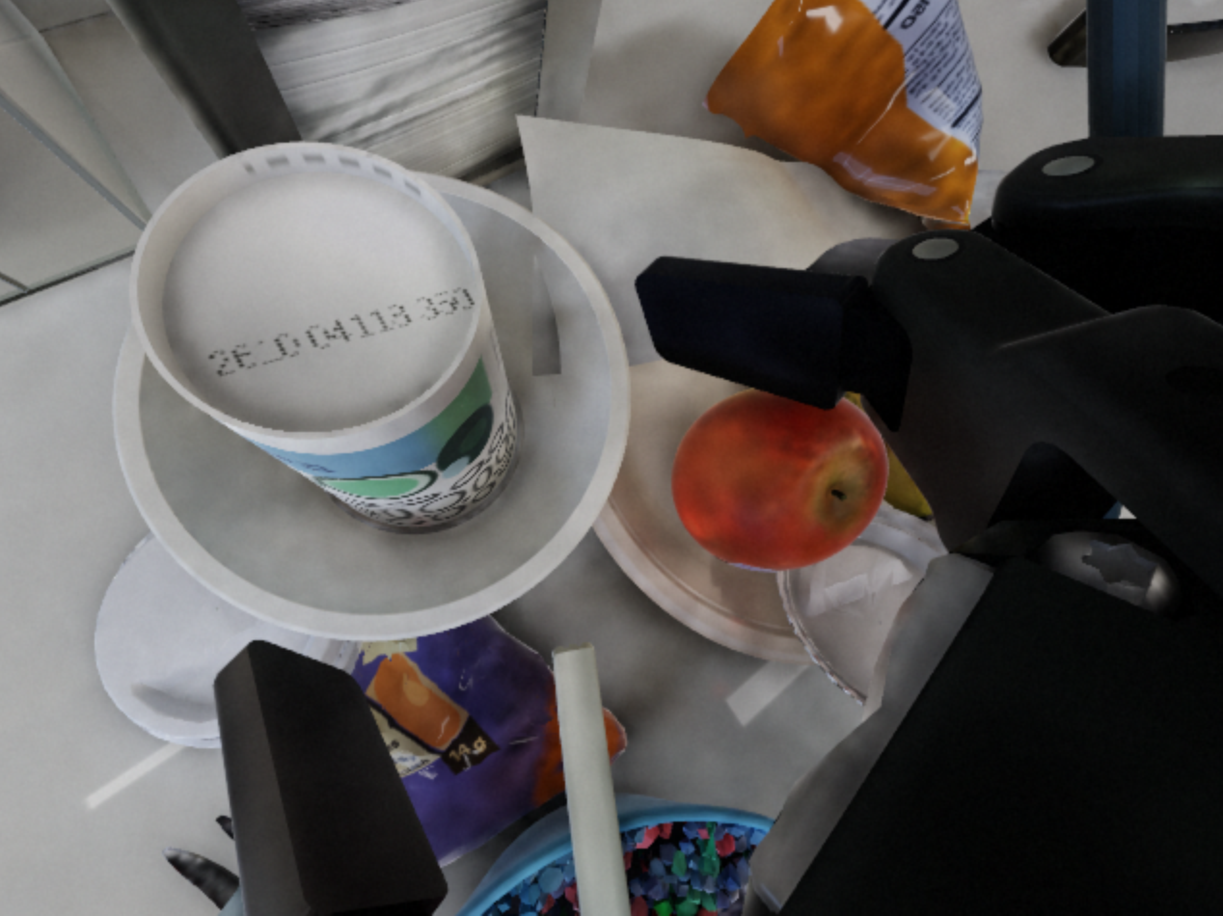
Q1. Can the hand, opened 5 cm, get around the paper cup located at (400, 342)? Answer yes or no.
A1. no

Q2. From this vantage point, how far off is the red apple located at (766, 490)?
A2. 14.1 cm

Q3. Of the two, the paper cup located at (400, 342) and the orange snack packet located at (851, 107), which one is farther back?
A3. the orange snack packet

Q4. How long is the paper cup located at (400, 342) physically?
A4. 11.8 cm

